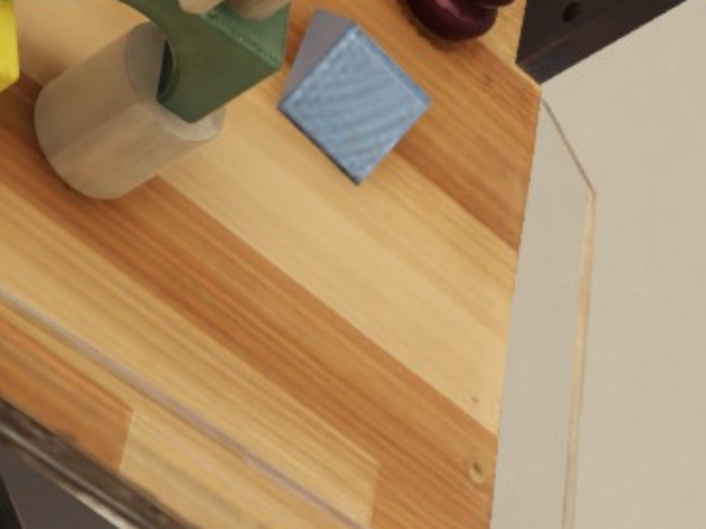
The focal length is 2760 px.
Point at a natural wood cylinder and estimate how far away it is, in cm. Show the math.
Pixel: (89, 138)
Edges: (87, 58), (161, 171)
Span in pixels = sqrt((161 - 87)^2 + (171 - 58)^2) = 135 px
Real span: about 2.9 cm
Depth = focal length * real span / span in pixels = 2760 * 2.9 / 135 = 59.3 cm
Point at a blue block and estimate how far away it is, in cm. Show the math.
Pixel: (365, 105)
Edges: (299, 48), (395, 144)
Span in pixels = sqrt((395 - 299)^2 + (144 - 48)^2) = 136 px
Real span: about 3.3 cm
Depth = focal length * real span / span in pixels = 2760 * 3.3 / 136 = 67.0 cm
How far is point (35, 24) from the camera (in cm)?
60.4
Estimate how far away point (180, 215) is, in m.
0.614
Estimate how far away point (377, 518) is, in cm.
62.0
